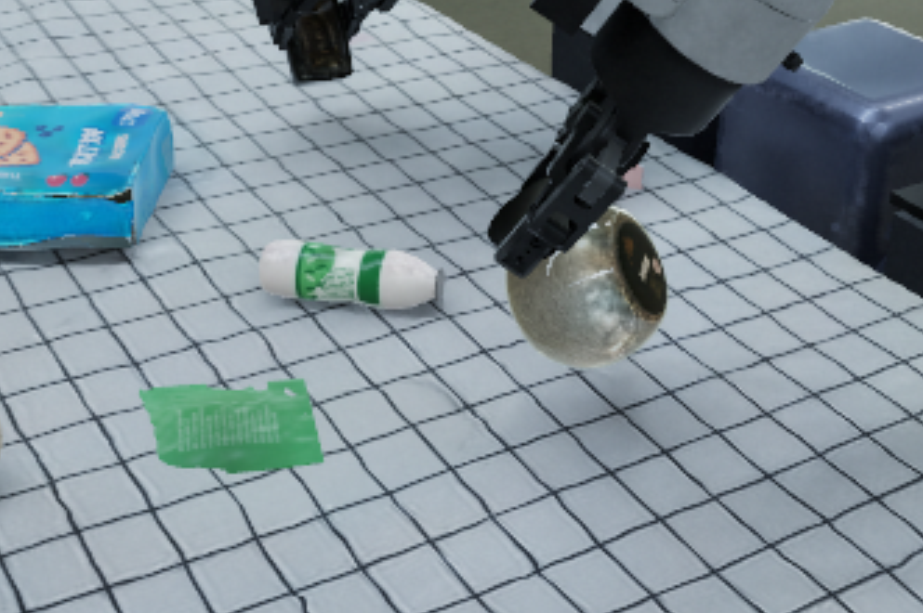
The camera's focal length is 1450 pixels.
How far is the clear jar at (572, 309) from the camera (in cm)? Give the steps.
Physical size ≈ 9.4 cm
Edge pixels: (525, 339), (660, 257)
Size in the image = sqrt((660 - 525)^2 + (339 - 257)^2) = 158 px
Distance from the camera = focal length * physical size / size in the image = 1450 * 9.4 / 158 = 86.3 cm
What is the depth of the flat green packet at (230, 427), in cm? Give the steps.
Physical size ≈ 8.9 cm
Edge pixels: (153, 432), (314, 423)
Size in the image = sqrt((314 - 153)^2 + (432 - 423)^2) = 161 px
Distance from the camera = focal length * physical size / size in the image = 1450 * 8.9 / 161 = 80.2 cm
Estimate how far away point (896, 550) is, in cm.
76.9
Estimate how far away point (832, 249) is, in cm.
106.7
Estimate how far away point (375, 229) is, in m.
1.048
